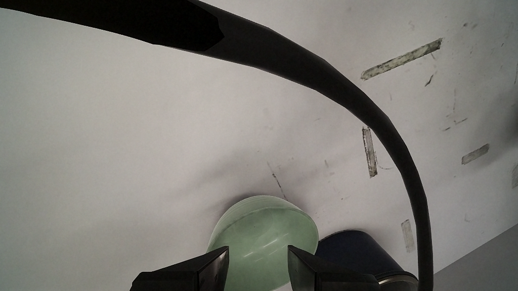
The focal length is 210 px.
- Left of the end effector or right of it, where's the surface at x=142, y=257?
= left
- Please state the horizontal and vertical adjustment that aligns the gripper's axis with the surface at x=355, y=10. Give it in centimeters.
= 10.0 to the right, 22.2 up
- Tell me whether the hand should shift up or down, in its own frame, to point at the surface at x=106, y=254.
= down
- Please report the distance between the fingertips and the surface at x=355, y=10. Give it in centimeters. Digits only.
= 25.0
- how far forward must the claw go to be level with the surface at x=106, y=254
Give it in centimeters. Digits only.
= 7.0
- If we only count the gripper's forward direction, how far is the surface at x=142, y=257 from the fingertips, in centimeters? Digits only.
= 8.5
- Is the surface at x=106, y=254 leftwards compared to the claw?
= yes
